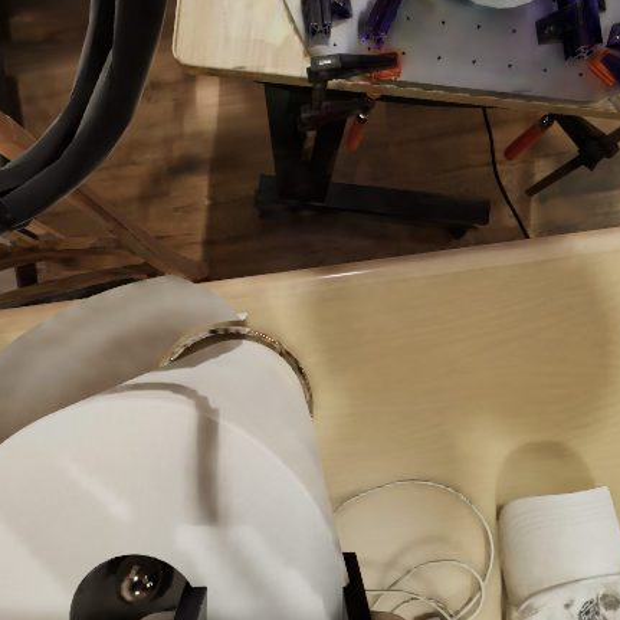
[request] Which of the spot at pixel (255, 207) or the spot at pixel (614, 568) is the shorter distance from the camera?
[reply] The spot at pixel (614, 568).
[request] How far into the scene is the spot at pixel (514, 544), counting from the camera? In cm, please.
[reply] 39.3 cm.
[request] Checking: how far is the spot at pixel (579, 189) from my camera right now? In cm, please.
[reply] 123.3 cm.
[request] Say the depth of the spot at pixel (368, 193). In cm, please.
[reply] 111.1 cm.
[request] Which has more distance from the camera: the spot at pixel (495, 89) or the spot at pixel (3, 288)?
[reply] The spot at pixel (3, 288).
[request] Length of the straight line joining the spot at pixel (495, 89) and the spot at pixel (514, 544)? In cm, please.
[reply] 48.7 cm.
